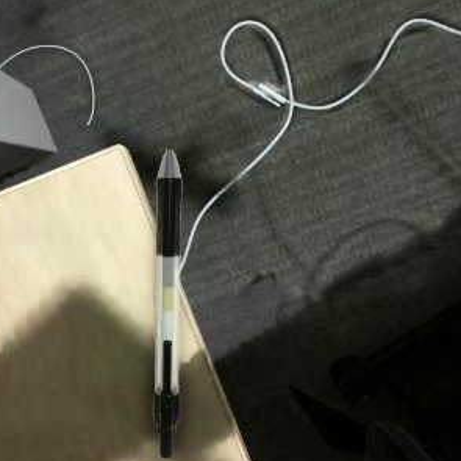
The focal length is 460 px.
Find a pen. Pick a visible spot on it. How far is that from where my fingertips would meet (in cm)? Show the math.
Where the fingertips would meet: pixel (174, 434), depth ≈ 11.7 cm
Pen: pixel (169, 296), depth ≈ 20.1 cm
Forward = object depth − fingertip depth = 20.1 − 11.7 = 8.4 cm
Right of the fingertips ≈ 0.0 cm
Down from the fingertips ≈ -2.6 cm
Straight-line distance = √(forward² + right² + down²) = √(8.4² + 0.0² + (-2.6)²) = 8.8 cm
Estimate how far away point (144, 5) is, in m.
0.897
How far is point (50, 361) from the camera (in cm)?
21.8
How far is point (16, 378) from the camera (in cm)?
22.0
